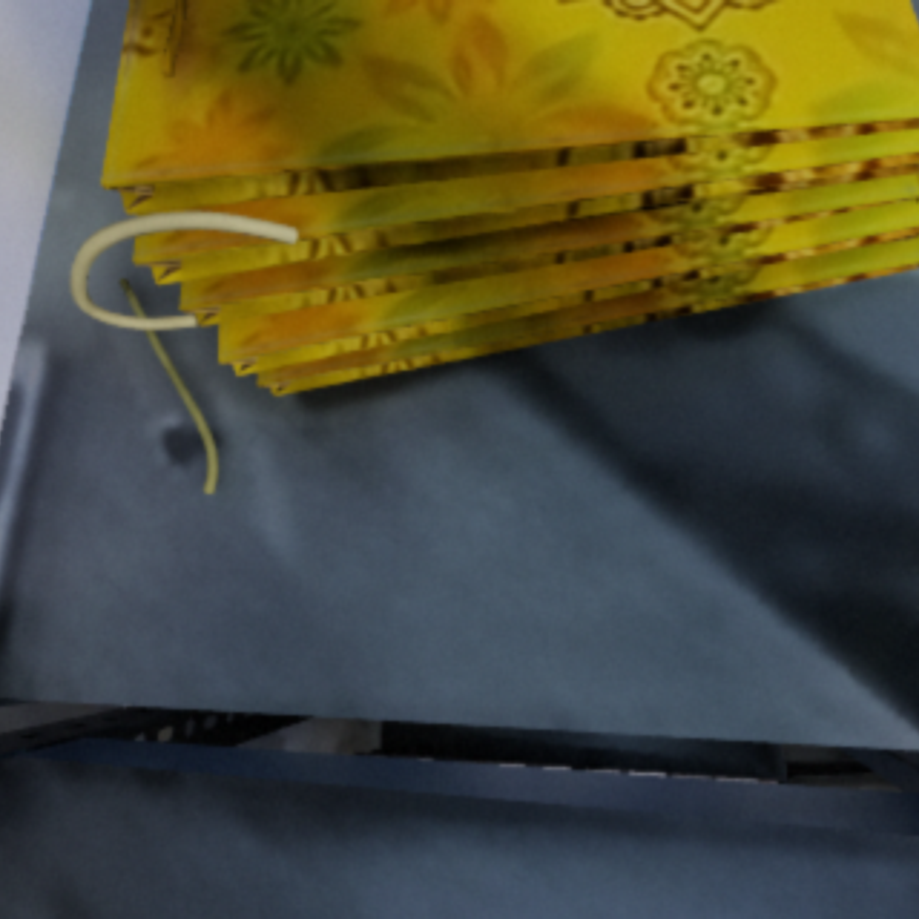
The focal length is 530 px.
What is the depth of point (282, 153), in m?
0.13
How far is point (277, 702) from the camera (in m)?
0.17
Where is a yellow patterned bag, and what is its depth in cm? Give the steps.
Location: (463, 199)
Edge pixels: (135, 250), (918, 163)
Size in the image = sqrt((918 - 135)^2 + (250 - 163)^2) = 788 px
Actual size ≈ 20.1 cm
Depth = focal length * actual size / size in the image = 530 * 20.1 / 788 = 13.5 cm
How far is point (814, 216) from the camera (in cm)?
13.9
